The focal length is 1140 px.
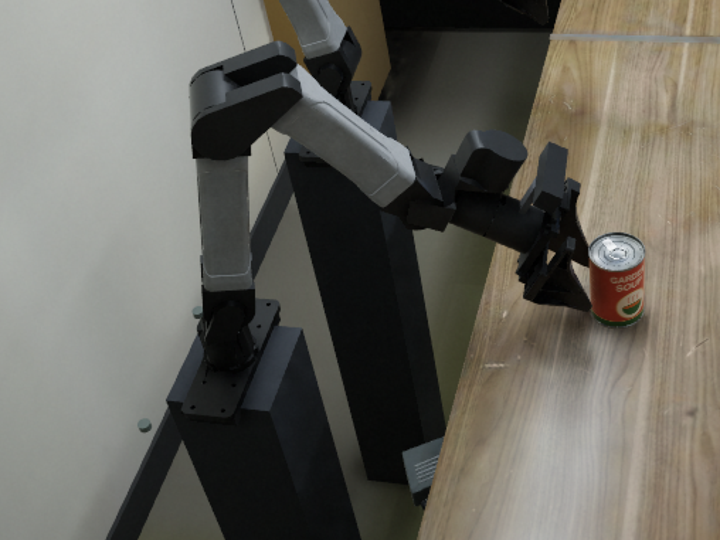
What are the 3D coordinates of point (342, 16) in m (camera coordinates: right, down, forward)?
(-0.047, -0.667, 2.978)

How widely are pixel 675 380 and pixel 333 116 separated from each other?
51.0 cm

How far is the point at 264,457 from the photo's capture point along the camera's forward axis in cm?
147.2

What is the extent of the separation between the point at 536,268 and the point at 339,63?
0.506m

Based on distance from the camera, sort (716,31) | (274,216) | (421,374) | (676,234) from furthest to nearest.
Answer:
1. (274,216)
2. (421,374)
3. (716,31)
4. (676,234)

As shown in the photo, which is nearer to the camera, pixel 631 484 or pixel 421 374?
pixel 631 484

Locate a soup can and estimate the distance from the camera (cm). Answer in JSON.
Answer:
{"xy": [624, 255], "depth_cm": 134.7}

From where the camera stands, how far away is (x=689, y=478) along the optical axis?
4.037 feet

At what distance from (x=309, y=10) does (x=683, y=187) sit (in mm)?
586

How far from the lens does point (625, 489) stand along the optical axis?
4.046 ft

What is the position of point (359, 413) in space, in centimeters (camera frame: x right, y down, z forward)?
(-0.1, 27.7, 220.6)

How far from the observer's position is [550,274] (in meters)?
1.304

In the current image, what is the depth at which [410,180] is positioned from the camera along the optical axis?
1261mm

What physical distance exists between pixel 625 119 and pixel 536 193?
495mm

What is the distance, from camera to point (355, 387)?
2.153 m

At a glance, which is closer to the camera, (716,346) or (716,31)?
(716,346)

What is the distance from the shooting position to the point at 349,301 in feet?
6.504

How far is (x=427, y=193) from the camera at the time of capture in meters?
1.276
